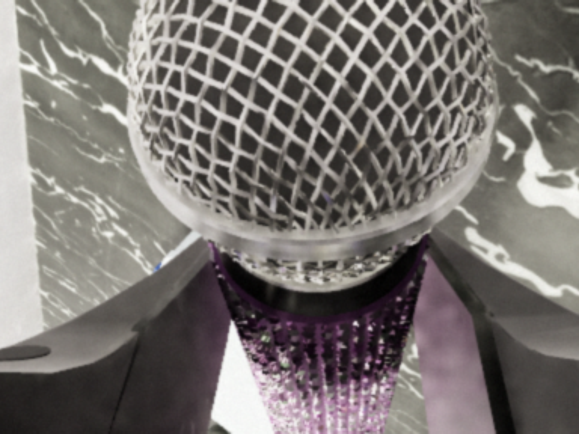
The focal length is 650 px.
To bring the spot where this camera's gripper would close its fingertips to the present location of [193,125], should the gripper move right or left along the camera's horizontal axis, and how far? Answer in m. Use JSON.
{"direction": "left", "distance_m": 0.018}

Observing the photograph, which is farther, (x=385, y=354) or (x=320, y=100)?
(x=385, y=354)

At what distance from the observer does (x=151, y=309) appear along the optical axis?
0.096 meters

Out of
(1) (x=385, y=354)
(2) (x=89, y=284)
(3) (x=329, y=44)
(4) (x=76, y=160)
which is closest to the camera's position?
(3) (x=329, y=44)

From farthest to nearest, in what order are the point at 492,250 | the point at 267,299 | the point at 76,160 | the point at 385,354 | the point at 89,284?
the point at 89,284, the point at 76,160, the point at 492,250, the point at 385,354, the point at 267,299

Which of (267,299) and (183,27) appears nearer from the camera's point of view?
(183,27)

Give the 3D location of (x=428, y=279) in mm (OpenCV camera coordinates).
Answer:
(26, 12, 121)

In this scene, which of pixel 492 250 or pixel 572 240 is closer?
pixel 572 240

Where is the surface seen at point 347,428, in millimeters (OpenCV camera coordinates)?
(15, 54, 165)

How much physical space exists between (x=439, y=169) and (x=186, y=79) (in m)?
0.031

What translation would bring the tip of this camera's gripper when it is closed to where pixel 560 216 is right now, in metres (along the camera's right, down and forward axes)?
(0.107, -0.001, 0.127)

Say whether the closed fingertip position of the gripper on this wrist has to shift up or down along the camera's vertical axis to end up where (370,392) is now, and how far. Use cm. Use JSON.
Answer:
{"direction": "down", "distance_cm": 3.9}

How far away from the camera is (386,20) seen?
6.8 cm

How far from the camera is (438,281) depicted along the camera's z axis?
112mm

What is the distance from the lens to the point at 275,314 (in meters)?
0.110

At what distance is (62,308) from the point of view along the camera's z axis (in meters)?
0.689

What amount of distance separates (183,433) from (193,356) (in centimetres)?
1.3

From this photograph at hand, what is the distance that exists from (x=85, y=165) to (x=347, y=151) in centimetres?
41.8

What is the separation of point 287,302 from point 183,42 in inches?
1.96

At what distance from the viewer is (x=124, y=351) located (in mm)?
83

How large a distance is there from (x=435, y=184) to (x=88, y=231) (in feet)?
1.595

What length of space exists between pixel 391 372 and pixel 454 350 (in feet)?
0.163

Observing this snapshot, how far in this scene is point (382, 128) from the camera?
0.069 metres

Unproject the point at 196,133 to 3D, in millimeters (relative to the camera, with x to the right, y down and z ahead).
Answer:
(-10, -9, 73)

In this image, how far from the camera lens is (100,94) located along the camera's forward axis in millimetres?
394

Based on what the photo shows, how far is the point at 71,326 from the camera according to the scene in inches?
3.59

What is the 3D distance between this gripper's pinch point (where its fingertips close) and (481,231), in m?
0.177
